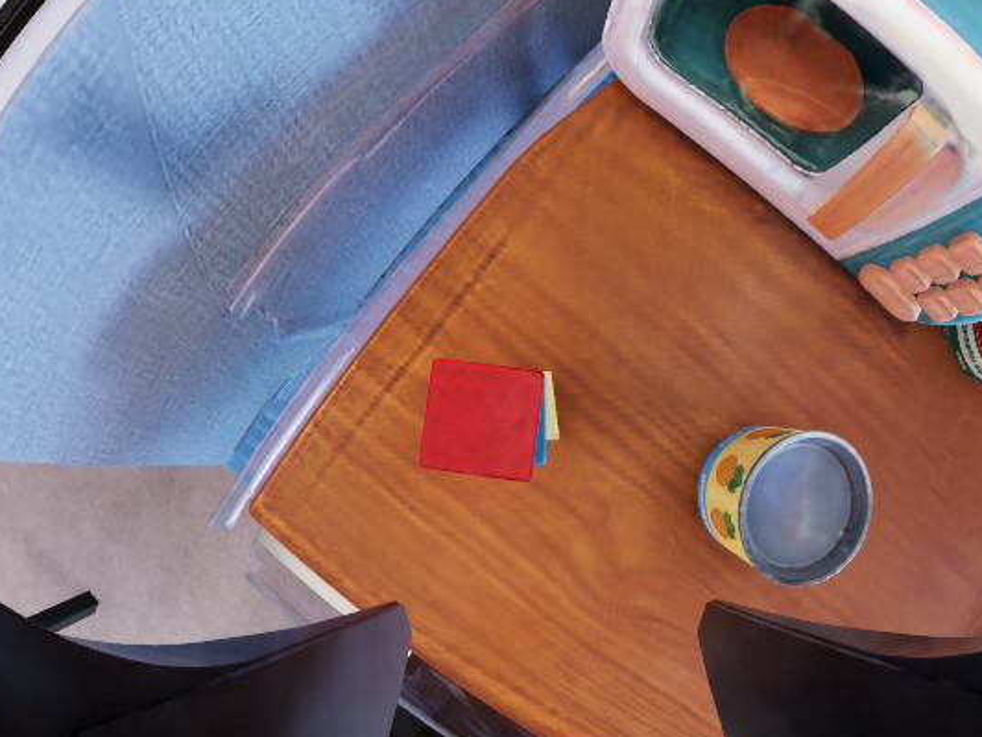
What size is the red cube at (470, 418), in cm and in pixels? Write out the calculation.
Actual size: about 3.0 cm
Edges: (424, 412), (538, 427)
Size in pixels = sqrt((538 - 424)^2 + (427 - 412)^2) = 115 px
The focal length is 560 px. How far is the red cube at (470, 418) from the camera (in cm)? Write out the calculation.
Depth = focal length * actual size / size in pixels = 560 * 3.0 / 115 = 14.6 cm
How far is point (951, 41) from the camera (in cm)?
11.5
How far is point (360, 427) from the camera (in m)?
0.260
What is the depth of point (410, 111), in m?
0.379
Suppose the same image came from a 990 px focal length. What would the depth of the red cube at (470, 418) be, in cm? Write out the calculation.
Depth = focal length * actual size / size in pixels = 990 * 3.0 / 115 = 25.8 cm
